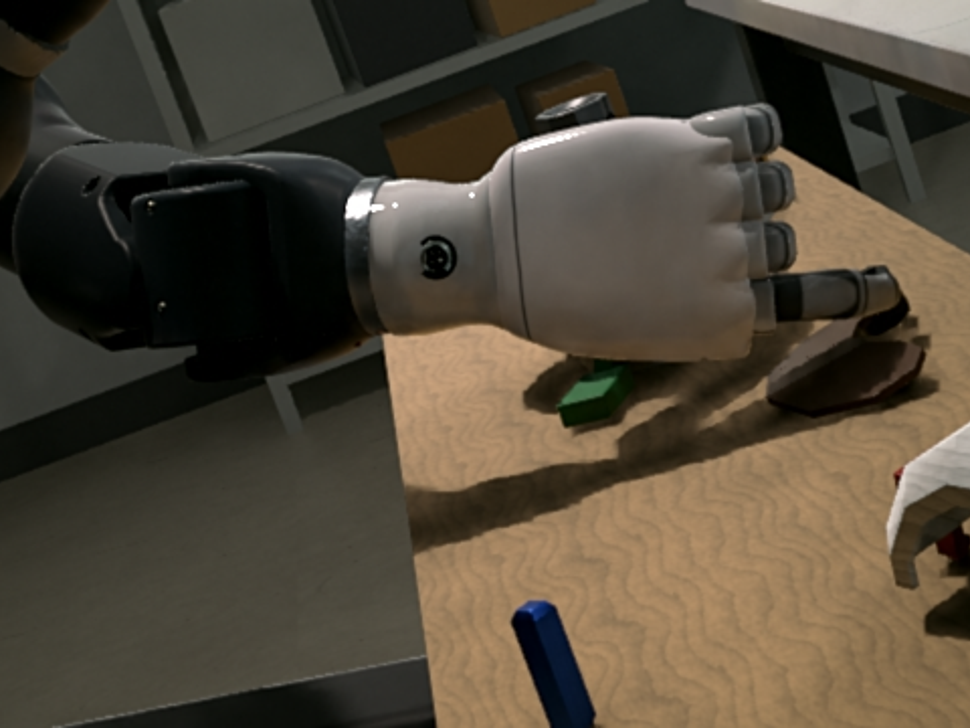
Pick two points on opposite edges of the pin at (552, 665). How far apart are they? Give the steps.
Actual size: about 1.3 cm
Opposite edges: (529, 675), (575, 657)
Apparent size = sqrt((575 - 529)^2 + (675 - 657)^2) = 49 px
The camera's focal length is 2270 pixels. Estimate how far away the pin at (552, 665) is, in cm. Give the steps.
Depth = focal length * actual size / apparent size = 2270 * 1.3 / 49 = 60.2 cm
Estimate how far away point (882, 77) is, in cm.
113.9
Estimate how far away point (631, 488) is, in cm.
75.7
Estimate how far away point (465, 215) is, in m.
0.769
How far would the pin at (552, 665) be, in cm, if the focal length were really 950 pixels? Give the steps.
Depth = focal length * actual size / apparent size = 950 * 1.3 / 49 = 25.2 cm
